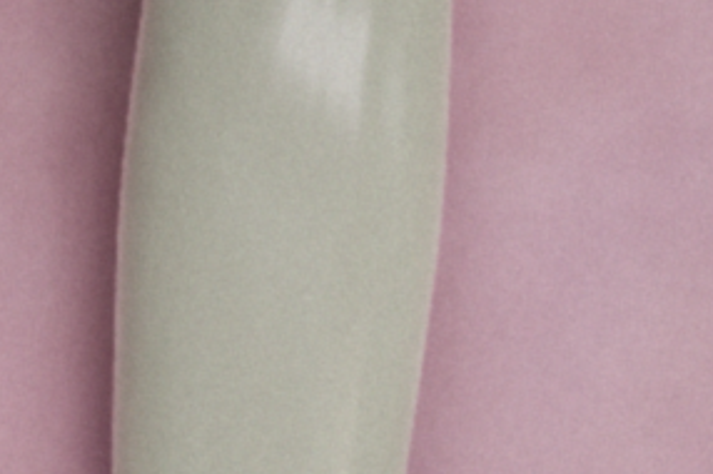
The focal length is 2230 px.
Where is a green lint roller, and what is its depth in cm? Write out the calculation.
Position in the image: (310, 455)
Opposite edges: (117, 293), (428, 314)
Size in pixels = √((428 − 117)² + (314 − 293)²) = 312 px
True size ≈ 2.9 cm
Distance = focal length × true size / size in pixels = 2230 × 2.9 / 312 = 20.7 cm
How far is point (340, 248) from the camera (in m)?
0.197
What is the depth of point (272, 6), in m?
0.185
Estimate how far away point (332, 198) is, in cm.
19.4
